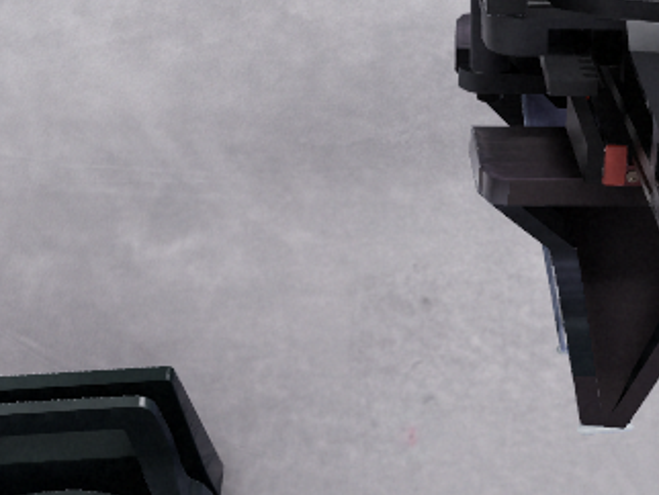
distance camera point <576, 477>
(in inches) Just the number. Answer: 22.5
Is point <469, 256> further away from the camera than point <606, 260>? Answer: Yep.
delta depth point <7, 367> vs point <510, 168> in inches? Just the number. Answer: 15.3
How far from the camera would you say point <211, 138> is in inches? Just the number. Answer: 28.5
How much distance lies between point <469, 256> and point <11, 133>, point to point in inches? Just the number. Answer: 9.8
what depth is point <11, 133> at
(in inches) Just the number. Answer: 29.5
